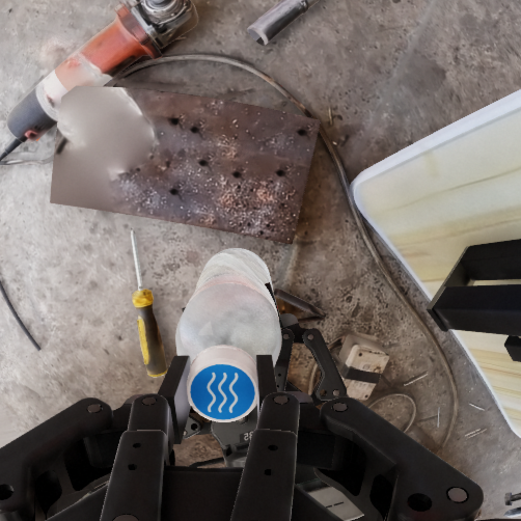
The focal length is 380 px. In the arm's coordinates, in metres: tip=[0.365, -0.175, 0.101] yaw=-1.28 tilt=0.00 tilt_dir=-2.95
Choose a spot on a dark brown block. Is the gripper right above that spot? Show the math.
Dark brown block: at (193, 139)
Spot straight below the gripper: (229, 332)
Gap right in the picture ≈ -0.047 m
Gap up in the picture ≈ 0.142 m
Picture right, in the arm's axes = (cos(yaw), sin(yaw)) = (cos(-1.28), sin(-1.28)) = (0.287, -0.958)
Picture up, in the arm's axes = (-sin(yaw), cos(yaw)) = (0.958, 0.287)
Move = gap right * picture right + gap up * picture up = -0.047 * (0.287, -0.958) + 0.142 * (0.958, 0.287) = (0.123, 0.086) m
Goal = tip + move = (0.365, -0.175) + (0.123, 0.086) = (0.488, -0.089) m
Distance to move = sqrt(0.123^2 + 0.086^2) = 0.150 m
Lined up (within 0.02 m)? 0.150 >= 0.02, so no
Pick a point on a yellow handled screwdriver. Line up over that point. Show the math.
Yellow handled screwdriver: at (146, 318)
Spot straight below the gripper: (229, 332)
Gap right in the picture ≈ -0.125 m
Gap up in the picture ≈ -0.076 m, after correcting for the viewing angle (in raw pixels, the point is above the landing spot)
Picture right, in the arm's axes = (cos(yaw), sin(yaw)) = (cos(-1.28), sin(-1.28)) = (0.287, -0.958)
Picture up, in the arm's axes = (-sin(yaw), cos(yaw)) = (0.958, 0.287)
Move = gap right * picture right + gap up * picture up = -0.125 * (0.287, -0.958) + (-0.076) * (0.958, 0.287) = (-0.109, 0.098) m
Goal = tip + move = (0.365, -0.175) + (-0.109, 0.098) = (0.256, -0.077) m
Distance to move = sqrt((-0.109)^2 + 0.098^2) = 0.147 m
Lined up before moving (within 0.02 m)? 0.147 >= 0.02, so no
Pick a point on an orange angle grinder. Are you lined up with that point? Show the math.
Orange angle grinder: at (170, 16)
Spot straight below the gripper: (229, 332)
Gap right in the picture ≈ -0.069 m
Gap up in the picture ≈ 0.296 m
Picture right, in the arm's axes = (cos(yaw), sin(yaw)) = (cos(-1.28), sin(-1.28)) = (0.287, -0.958)
Picture up, in the arm's axes = (-sin(yaw), cos(yaw)) = (0.958, 0.287)
Move = gap right * picture right + gap up * picture up = -0.069 * (0.287, -0.958) + 0.296 * (0.958, 0.287) = (0.264, 0.151) m
Goal = tip + move = (0.365, -0.175) + (0.264, 0.151) = (0.629, -0.024) m
Distance to move = sqrt(0.264^2 + 0.151^2) = 0.304 m
Lined up (within 0.02 m)? 0.304 >= 0.02, so no
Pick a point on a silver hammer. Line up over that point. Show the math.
Silver hammer: at (283, 11)
Spot straight below the gripper: (229, 332)
Gap right in the picture ≈ 0.063 m
Gap up in the picture ≈ 0.313 m
Picture right, in the arm's axes = (cos(yaw), sin(yaw)) = (cos(-1.28), sin(-1.28)) = (0.287, -0.958)
Picture up, in the arm's axes = (-sin(yaw), cos(yaw)) = (0.958, 0.287)
Move = gap right * picture right + gap up * picture up = 0.063 * (0.287, -0.958) + 0.313 * (0.958, 0.287) = (0.318, 0.029) m
Goal = tip + move = (0.365, -0.175) + (0.318, 0.029) = (0.683, -0.146) m
Distance to move = sqrt(0.318^2 + 0.029^2) = 0.319 m
Lined up before moving (within 0.02 m)? 0.319 >= 0.02, so no
